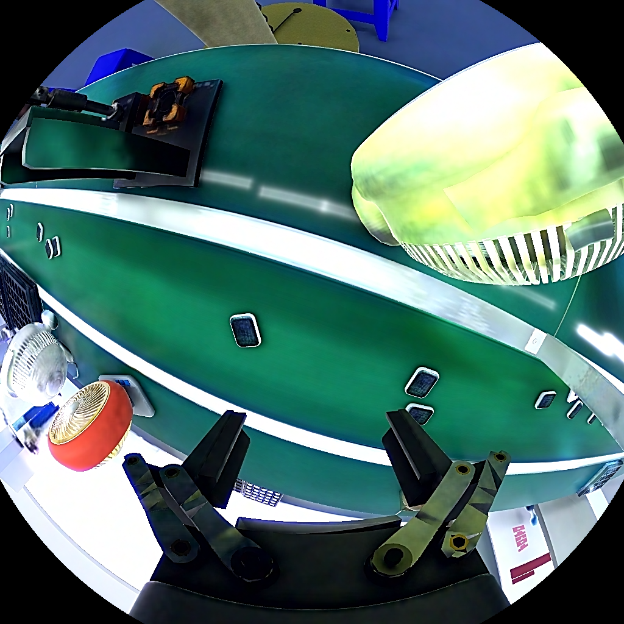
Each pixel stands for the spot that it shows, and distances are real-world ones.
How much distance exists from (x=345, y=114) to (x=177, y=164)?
0.207 m

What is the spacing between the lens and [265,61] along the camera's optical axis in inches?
7.56

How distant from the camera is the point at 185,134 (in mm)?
229

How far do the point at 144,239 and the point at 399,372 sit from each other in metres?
0.434

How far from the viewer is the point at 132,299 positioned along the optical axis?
13.88 inches

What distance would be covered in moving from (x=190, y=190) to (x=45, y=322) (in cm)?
66.0

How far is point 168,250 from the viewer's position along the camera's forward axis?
1.013ft

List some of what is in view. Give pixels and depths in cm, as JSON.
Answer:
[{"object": "coral desk fan", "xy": [87, 416], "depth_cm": 29.3}, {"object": "black press fixture", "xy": [114, 149], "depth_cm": 13.2}, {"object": "white desk fan", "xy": [46, 375], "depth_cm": 34.5}]

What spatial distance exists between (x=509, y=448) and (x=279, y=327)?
55.5 centimetres

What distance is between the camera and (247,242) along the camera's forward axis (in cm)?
28.6

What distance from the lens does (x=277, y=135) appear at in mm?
234

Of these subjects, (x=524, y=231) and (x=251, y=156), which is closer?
(x=524, y=231)

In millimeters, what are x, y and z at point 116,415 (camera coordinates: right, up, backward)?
(-370, -195, -327)

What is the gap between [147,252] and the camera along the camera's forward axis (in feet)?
1.034

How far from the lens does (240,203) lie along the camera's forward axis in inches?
10.63

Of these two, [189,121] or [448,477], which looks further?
[189,121]

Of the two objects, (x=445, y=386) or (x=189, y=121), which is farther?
(x=445, y=386)

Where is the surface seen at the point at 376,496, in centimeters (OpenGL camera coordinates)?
(15.3, -44.0, -45.0)
